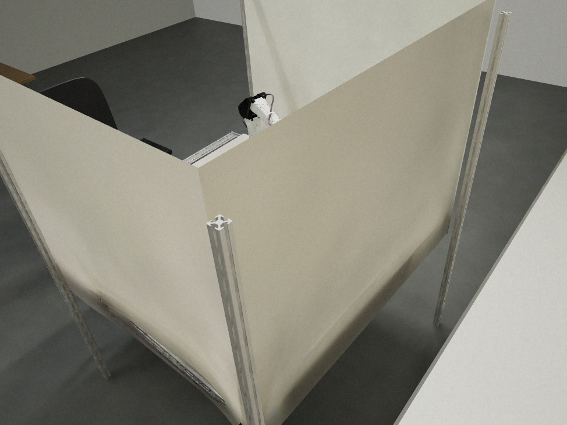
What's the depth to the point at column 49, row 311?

2.69 m

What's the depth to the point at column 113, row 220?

1.18 m

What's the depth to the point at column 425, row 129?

1.44 m

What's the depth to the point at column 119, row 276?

1.45 m

